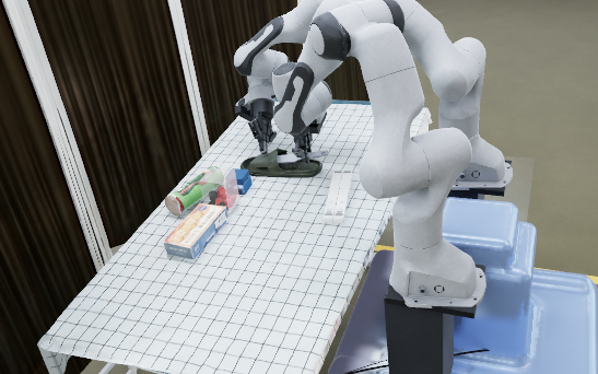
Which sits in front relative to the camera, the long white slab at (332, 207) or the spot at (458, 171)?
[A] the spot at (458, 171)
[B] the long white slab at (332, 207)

A

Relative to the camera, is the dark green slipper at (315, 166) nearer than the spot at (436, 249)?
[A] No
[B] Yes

A

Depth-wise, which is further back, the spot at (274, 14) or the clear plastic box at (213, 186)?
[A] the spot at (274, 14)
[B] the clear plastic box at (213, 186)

A

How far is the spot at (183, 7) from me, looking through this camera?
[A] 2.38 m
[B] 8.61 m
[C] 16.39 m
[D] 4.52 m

A

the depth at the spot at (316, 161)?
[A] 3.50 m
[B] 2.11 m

B

